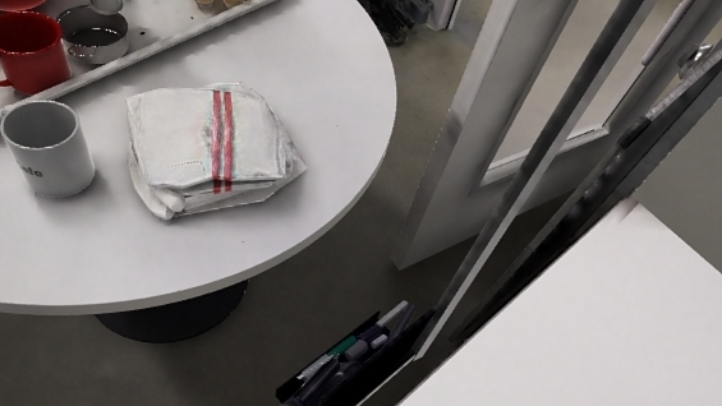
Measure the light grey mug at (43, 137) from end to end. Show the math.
Physical span ≈ 12.2 cm
Endpoints: (31, 100), (63, 196)
Apparent span = √((63 - 31)² + (196 - 100)²) = 101 px
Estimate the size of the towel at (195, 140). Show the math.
Physical span ≈ 18.3 cm
Endpoints: (141, 146), (280, 133)
Apparent span = √((280 - 141)² + (146 - 133)²) = 140 px
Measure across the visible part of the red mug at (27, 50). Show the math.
Physical span ≈ 11.3 cm
Endpoints: (20, 91), (34, 11)
Apparent span = √((34 - 20)² + (91 - 11)²) = 81 px
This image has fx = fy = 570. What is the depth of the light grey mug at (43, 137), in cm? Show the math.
Depth = focal length × physical span / apparent span = 570 × 12.2 / 101 = 68.9 cm
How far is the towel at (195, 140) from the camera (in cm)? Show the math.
Depth = focal length × physical span / apparent span = 570 × 18.3 / 140 = 74.5 cm
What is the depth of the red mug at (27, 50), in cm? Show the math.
Depth = focal length × physical span / apparent span = 570 × 11.3 / 81 = 79.5 cm
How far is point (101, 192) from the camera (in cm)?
76.5
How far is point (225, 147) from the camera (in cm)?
76.2
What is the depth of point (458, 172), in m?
1.341
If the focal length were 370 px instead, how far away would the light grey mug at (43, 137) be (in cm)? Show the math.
Depth = focal length × physical span / apparent span = 370 × 12.2 / 101 = 44.7 cm
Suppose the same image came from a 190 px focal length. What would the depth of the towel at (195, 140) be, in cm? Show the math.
Depth = focal length × physical span / apparent span = 190 × 18.3 / 140 = 24.8 cm
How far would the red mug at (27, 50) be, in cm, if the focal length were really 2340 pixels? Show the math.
Depth = focal length × physical span / apparent span = 2340 × 11.3 / 81 = 326.4 cm
